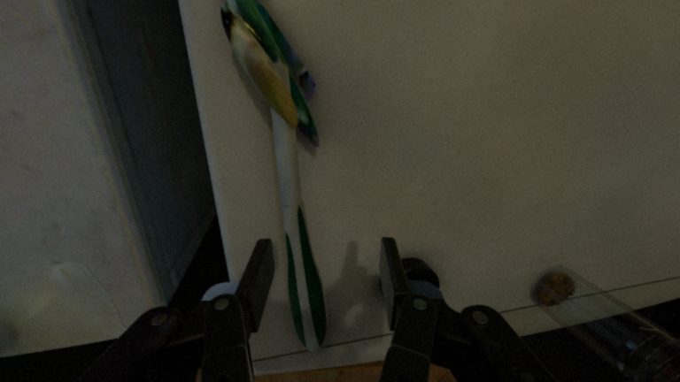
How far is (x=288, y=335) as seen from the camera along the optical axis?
0.249m

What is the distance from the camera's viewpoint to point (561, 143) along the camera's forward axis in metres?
0.244

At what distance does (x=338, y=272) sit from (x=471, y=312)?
15.3 cm

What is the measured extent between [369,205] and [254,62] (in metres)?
0.131

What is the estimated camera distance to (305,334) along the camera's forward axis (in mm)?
224

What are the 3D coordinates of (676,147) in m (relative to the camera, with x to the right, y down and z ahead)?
(0.316, -0.041, 0.274)

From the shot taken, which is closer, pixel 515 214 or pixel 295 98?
pixel 295 98

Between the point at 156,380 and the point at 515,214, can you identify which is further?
the point at 515,214

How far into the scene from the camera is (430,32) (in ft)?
0.628

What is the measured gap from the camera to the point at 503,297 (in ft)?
0.952

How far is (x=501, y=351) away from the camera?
0.278 ft

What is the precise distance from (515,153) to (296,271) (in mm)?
197

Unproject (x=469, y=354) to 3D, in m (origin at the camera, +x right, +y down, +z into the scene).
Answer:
(0.042, 0.053, 0.095)

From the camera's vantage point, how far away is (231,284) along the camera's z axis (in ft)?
0.385

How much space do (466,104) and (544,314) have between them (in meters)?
0.252

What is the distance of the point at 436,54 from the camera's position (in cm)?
19.7

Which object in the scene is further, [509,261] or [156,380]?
[509,261]
